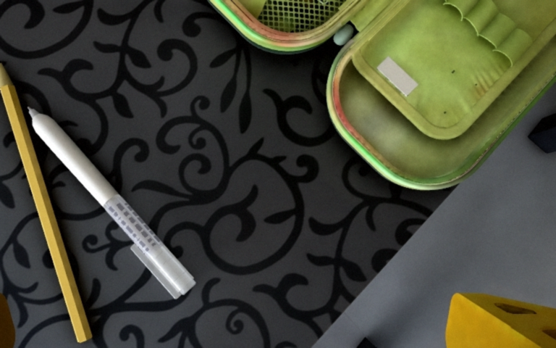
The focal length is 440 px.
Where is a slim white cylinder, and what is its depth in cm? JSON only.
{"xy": [108, 196], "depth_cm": 24.6}
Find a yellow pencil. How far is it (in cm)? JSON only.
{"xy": [27, 143], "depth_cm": 25.1}
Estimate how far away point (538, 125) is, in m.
0.72
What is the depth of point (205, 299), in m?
0.25
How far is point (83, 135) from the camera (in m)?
0.26
